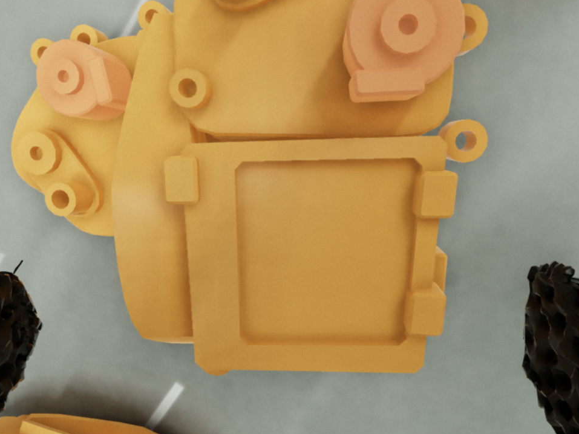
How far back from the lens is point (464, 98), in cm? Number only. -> 11.9
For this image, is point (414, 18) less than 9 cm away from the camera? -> Yes
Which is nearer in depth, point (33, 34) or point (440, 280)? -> point (440, 280)
